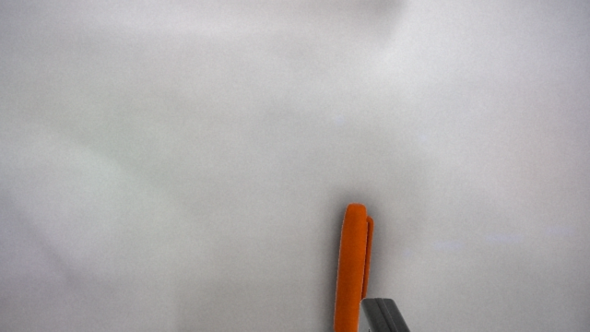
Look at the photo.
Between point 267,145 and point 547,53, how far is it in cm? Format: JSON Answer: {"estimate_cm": 13.4}
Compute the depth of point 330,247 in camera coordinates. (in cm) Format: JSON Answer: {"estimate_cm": 23.9}
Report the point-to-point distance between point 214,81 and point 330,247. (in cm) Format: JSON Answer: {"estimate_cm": 9.7}
